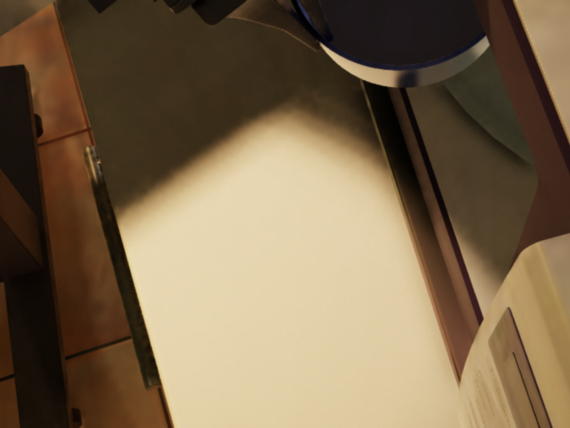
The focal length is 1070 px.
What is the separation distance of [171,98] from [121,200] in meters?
0.074

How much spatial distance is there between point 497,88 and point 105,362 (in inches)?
43.59

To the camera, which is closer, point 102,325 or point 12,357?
point 12,357

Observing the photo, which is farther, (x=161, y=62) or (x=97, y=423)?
(x=97, y=423)

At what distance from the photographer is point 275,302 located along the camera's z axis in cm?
62.1

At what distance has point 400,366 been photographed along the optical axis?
1.970ft

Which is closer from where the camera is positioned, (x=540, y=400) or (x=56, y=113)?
(x=540, y=400)

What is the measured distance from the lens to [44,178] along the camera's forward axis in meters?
1.702

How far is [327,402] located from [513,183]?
0.522 feet

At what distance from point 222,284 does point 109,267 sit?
40.79 inches

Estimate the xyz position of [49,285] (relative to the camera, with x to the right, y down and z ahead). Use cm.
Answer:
(-33.4, 10.2, 151.4)

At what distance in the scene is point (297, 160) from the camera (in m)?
0.653

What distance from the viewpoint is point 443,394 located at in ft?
1.944

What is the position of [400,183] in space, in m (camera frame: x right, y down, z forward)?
(0.067, -0.017, 0.618)

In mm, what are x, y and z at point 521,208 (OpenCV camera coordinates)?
(125, -3, 564)

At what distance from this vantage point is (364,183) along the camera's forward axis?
0.643 meters

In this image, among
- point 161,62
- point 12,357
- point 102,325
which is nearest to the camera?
point 161,62

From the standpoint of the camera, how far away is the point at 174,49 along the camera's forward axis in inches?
27.14

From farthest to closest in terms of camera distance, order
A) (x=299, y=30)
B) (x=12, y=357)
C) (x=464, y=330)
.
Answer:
(x=12, y=357), (x=464, y=330), (x=299, y=30)

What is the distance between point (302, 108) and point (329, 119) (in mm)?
18

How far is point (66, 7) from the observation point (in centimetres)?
70.9

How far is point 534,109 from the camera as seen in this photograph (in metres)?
0.330

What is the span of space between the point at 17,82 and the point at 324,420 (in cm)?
117.9
